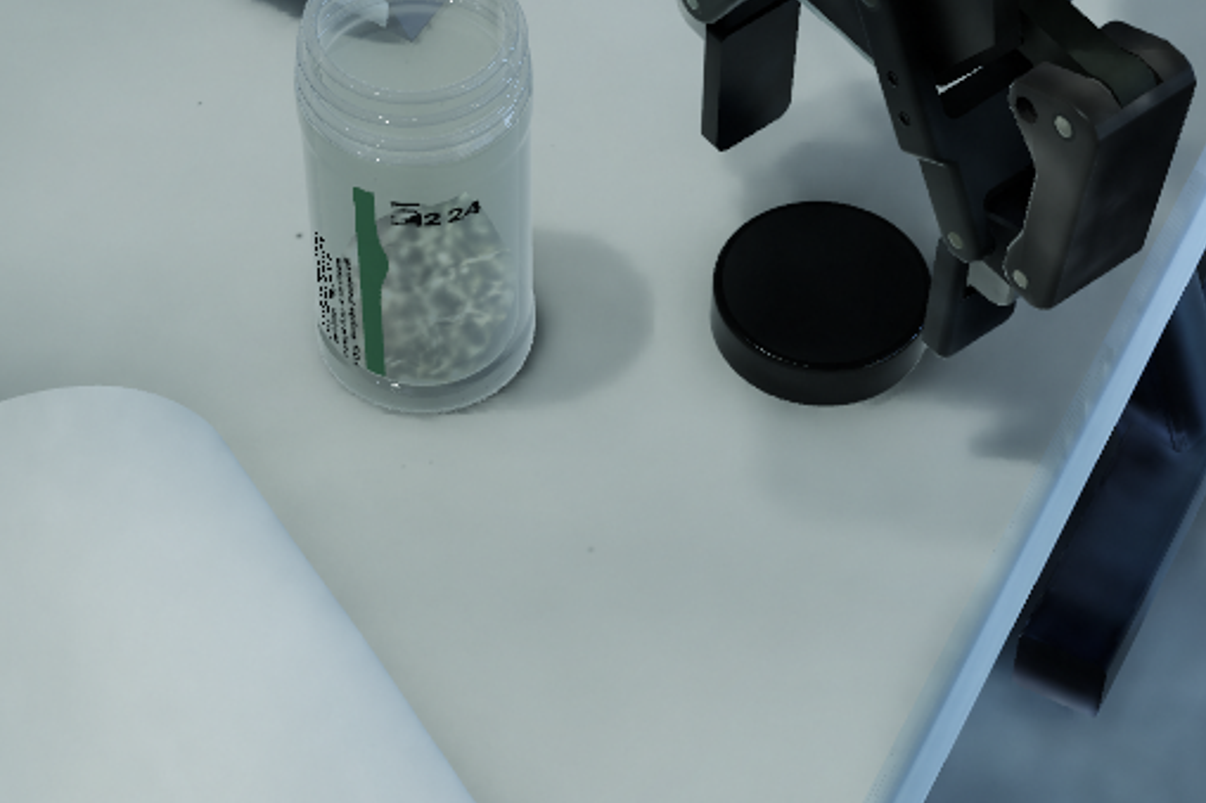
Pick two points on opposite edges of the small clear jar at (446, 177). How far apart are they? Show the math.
Actual size ≈ 4.6 cm
Edges: (305, 179), (530, 177)
Size in the image = √((530 - 305)² + (179 - 177)²) = 225 px
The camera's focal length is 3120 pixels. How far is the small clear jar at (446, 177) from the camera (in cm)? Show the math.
Depth = focal length · actual size / size in the image = 3120 · 4.6 / 225 = 63.8 cm
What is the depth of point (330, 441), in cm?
67.7
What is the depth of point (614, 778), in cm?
63.2
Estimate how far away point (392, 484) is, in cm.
67.1
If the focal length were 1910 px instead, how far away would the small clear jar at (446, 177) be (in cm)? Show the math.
Depth = focal length · actual size / size in the image = 1910 · 4.6 / 225 = 39.0 cm
